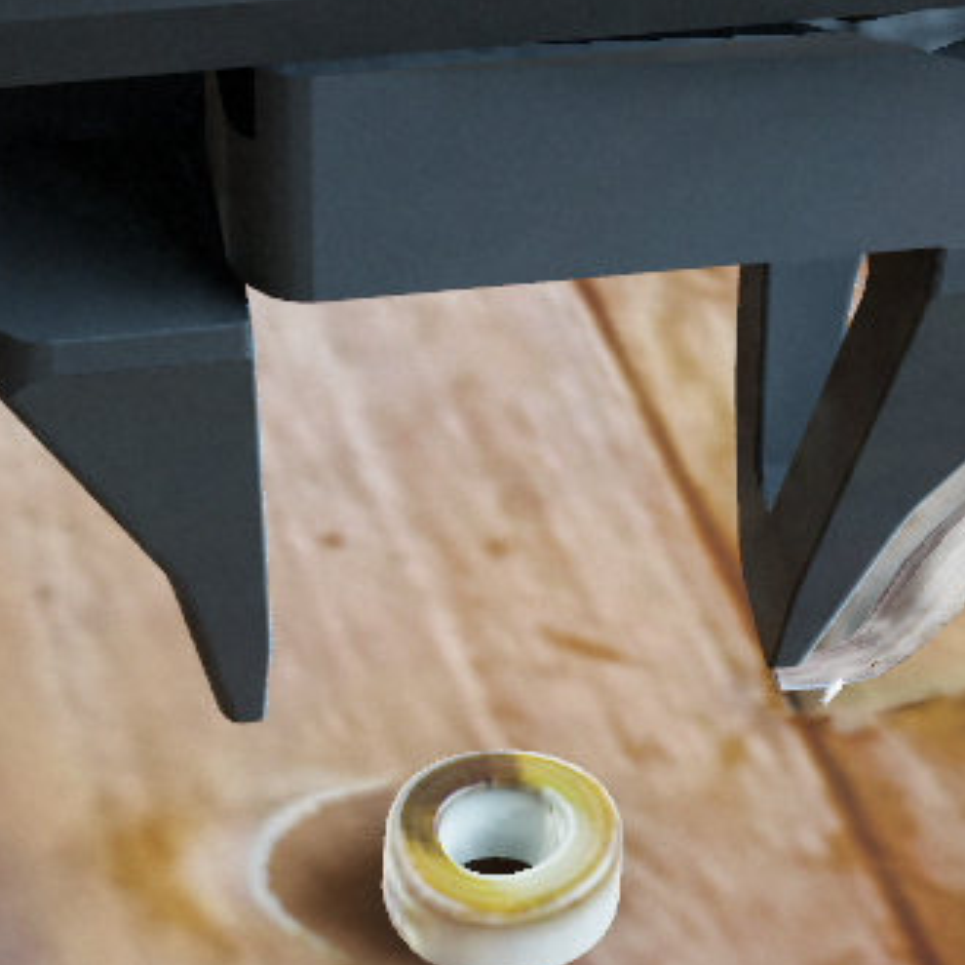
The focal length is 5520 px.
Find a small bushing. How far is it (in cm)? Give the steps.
Position in the image: (501, 791)
Edge pixels: (383, 865), (619, 865)
Apparent span = 619 - 383 = 236 px
True span ~ 2.1 cm
Depth = focal length * true span / apparent span = 5520 * 2.1 / 236 = 49.1 cm
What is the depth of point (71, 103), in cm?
41.0
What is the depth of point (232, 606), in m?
0.45
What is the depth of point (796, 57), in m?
0.40
